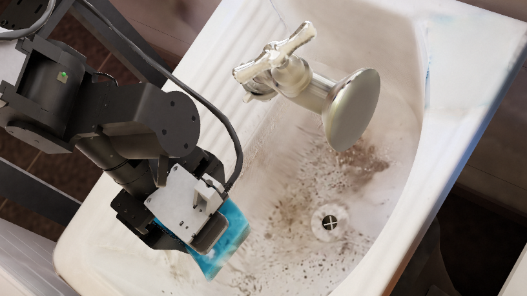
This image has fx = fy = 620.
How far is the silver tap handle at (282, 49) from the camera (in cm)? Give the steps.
True size ≈ 5.5 cm
Opposite edges: (235, 78), (316, 29)
Size in pixels = sqrt((316 - 235)^2 + (78 - 29)^2) = 95 px
Depth = focal length * true size / size in pixels = 620 * 5.5 / 95 = 35.9 cm
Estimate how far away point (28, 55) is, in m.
0.50
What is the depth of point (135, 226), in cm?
60.7
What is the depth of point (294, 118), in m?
0.91
